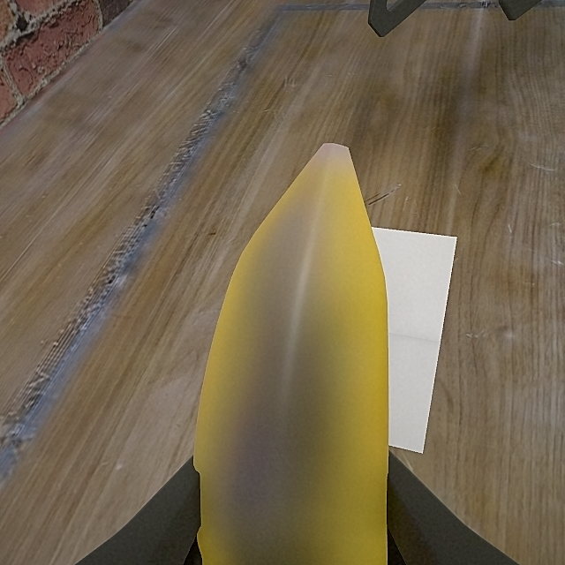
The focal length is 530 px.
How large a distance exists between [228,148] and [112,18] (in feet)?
1.369

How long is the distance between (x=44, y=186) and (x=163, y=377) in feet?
0.939

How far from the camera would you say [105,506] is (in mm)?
315

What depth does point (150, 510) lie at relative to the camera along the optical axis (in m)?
0.082

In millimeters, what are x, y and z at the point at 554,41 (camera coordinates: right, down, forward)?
(302, -267, 583)

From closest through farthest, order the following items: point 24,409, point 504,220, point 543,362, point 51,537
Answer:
point 51,537
point 543,362
point 24,409
point 504,220

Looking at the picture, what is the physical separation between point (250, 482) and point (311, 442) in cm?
1.2

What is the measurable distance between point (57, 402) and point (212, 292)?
0.442ft

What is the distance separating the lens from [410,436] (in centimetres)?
31.4

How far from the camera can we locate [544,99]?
1.697ft

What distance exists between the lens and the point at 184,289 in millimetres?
420

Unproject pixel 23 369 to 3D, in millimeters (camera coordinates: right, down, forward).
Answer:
(-192, 64, 390)

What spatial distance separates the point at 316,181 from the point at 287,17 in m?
0.716

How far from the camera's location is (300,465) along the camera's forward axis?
0.276 ft

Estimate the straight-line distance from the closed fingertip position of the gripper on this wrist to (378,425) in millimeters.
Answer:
31

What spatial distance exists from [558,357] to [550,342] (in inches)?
0.46

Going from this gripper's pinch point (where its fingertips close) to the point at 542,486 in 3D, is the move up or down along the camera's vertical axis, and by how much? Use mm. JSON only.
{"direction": "down", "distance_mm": 71}

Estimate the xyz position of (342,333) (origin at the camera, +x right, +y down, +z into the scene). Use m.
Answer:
(0.010, 0.008, 0.087)

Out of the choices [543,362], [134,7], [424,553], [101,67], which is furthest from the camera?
[134,7]

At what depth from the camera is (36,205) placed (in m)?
0.520

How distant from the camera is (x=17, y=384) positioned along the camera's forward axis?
1.254 feet

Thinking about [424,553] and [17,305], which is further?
[17,305]

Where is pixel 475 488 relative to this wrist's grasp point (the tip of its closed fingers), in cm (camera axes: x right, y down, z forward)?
(10.5, 7.4, 18.0)

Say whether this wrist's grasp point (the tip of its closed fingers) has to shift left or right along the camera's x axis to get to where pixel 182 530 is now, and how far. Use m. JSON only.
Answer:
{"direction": "left", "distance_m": 0.018}

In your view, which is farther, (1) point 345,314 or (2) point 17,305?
(2) point 17,305

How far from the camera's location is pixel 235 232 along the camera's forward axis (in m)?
0.455

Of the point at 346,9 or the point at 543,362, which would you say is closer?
the point at 543,362
